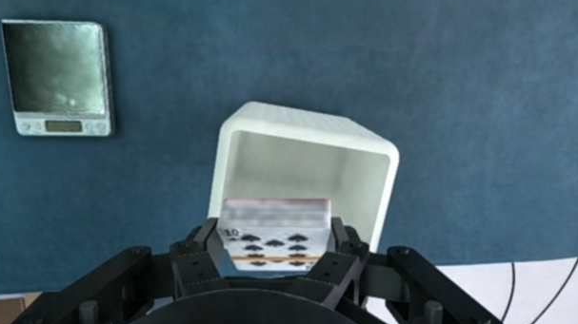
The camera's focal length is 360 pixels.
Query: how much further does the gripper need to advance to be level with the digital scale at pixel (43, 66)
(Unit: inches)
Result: 8.5in from the fingertips.
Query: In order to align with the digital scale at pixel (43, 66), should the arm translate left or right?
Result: Left, judging by the image.
